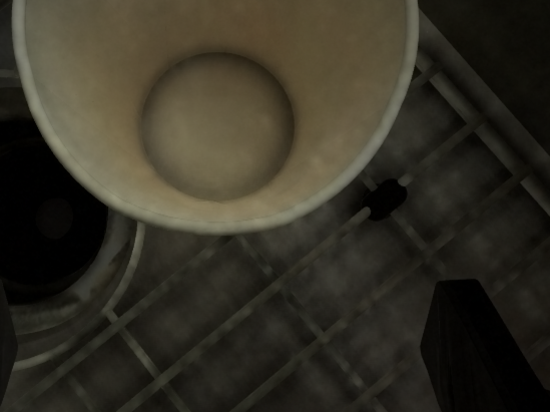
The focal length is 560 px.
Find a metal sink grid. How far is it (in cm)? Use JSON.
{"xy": [384, 206], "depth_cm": 22.1}
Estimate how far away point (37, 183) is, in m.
0.32
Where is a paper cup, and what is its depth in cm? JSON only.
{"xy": [282, 70], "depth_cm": 21.3}
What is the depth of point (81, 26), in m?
0.15
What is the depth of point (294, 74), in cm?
20.5
